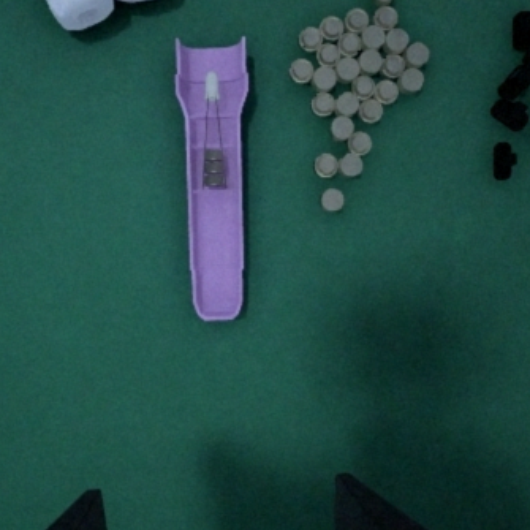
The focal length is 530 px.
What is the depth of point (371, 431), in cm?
18.2
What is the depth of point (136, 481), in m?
0.182
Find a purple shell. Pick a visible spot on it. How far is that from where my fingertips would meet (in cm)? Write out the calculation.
Where the fingertips would meet: pixel (219, 505), depth ≈ 11.1 cm
Purple shell: pixel (211, 168), depth ≈ 16.8 cm
Ahead = object depth − fingertip depth = 16.8 − 11.1 = 5.7 cm
Right of the fingertips ≈ -0.1 cm
Down from the fingertips ≈ -8.1 cm
Distance = √(ahead² + right² + down²) = √(5.7² + (-0.1)² + (-8.1)²) = 9.9 cm
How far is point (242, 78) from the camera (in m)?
0.170
